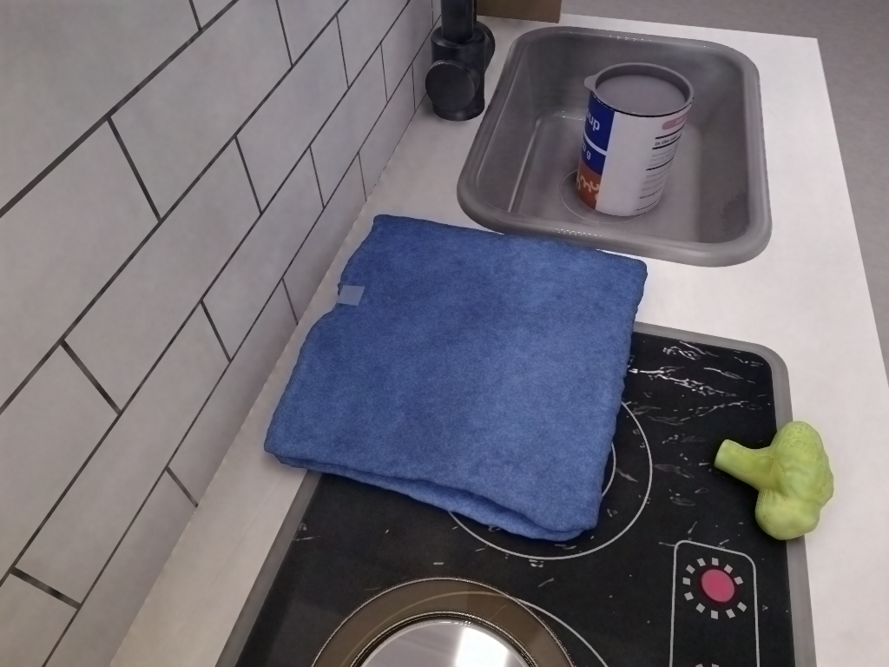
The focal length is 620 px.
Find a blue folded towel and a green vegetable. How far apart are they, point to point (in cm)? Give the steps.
Blue folded towel: pixel (500, 360), depth ≈ 26.8 cm
Green vegetable: pixel (786, 477), depth ≈ 22.3 cm
Difference across the image ≈ 10.7 cm
Depth difference = 26.8 − 22.3 = 4.5 cm
Straight-line distance = √(difference across the image² + depth difference²) = √(10.7² + 4.5²) = 11.6 cm
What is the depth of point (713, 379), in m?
0.278
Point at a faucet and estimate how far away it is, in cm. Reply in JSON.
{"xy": [458, 22], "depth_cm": 37.5}
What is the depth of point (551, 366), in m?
0.264
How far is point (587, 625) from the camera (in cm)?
21.5
